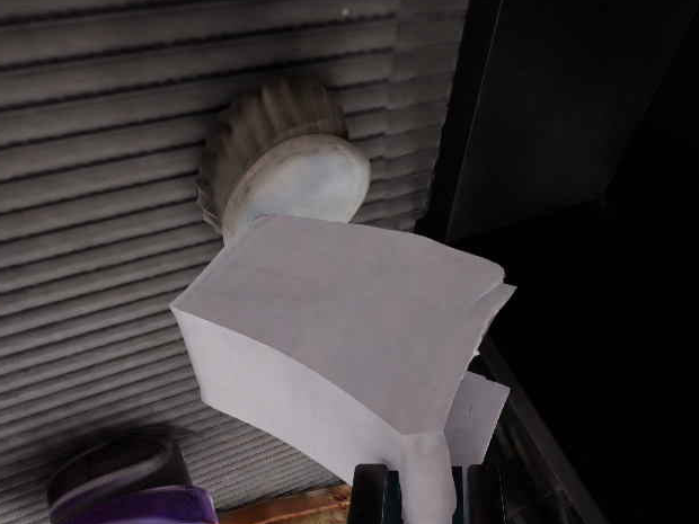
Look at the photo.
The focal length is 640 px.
Quick one: depth of the point at (x=155, y=302)? A rough figure will do. Answer in a sentence. The camera sees the point at (x=155, y=302) at a depth of 25 cm.
What's the distance between the point at (x=479, y=73) and the point at (x=412, y=248)? A rough figure will do. Answer in a sentence. The point at (x=479, y=73) and the point at (x=412, y=248) sit about 8 cm from each other.
Which is nearest the camera out of the point at (x=410, y=192) and the point at (x=412, y=248)? Answer in a sentence. Of the point at (x=412, y=248) and the point at (x=410, y=192), the one nearer the lens is the point at (x=412, y=248).
closest to cam between the point at (x=417, y=8) and the point at (x=679, y=85)? Answer in a sentence. Of the point at (x=679, y=85) and the point at (x=417, y=8), the one nearer the lens is the point at (x=417, y=8).
What's the camera's distance to the point at (x=479, y=73)? A rough figure will do. Answer in a sentence. The distance between the lens and the point at (x=479, y=73) is 20 cm.
Camera distance of the point at (x=343, y=363)? A rough figure will do. Answer in a sentence. From the lens, the point at (x=343, y=363) is about 12 cm away.
